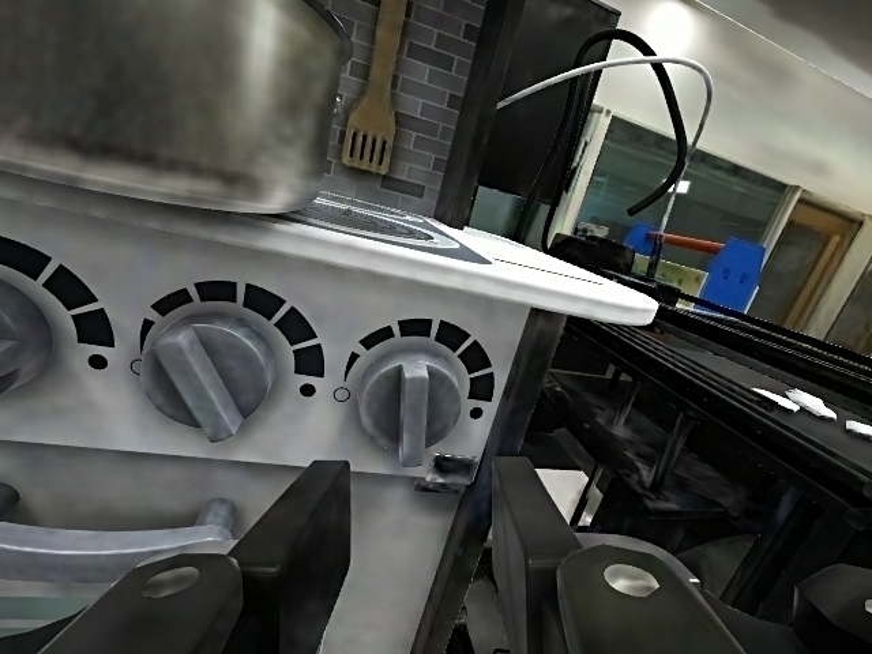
Operator: How far away does the wooden spatula at (363, 120) sit from the point where this was shot, in cm? Answer in a sentence.
Robot: The wooden spatula at (363, 120) appears at a camera distance of 35.5 centimeters.
Operator: The wooden spatula at (363, 120), relative to the gripper: left side or right side? Answer in a sentence.
Robot: In the photo, the wooden spatula at (363, 120) is found to the left of the gripper.
Operator: Is pixel (710, 383) left or right of the robot hand? Tell me briefly.
Robot: Pixel (710, 383) is positioned to the gripper's right.
Operator: Would the gripper still be short of the hob knob at (424, 409) after advancing 11 centimeters in the direction it points?
Robot: nope
